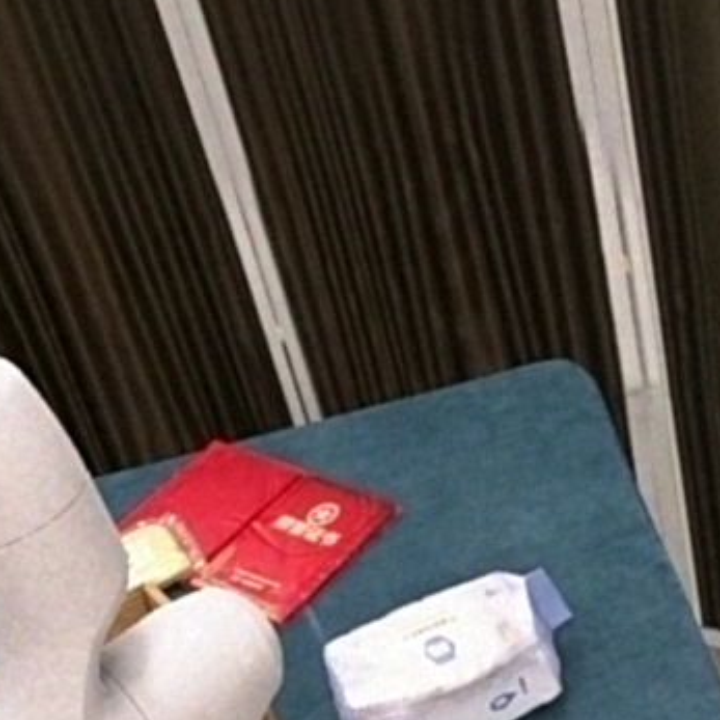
Operator: What's the depth of pixel column 181, row 314 in this frame in m?
Robot: 2.26 m.
Operator: Along the viewing direction, how far away is pixel column 447, row 544 in m?
Robot: 1.70 m.
Operator: Would pixel column 499, row 592 be farther from the viewpoint than pixel column 640, row 137?
Robot: No.
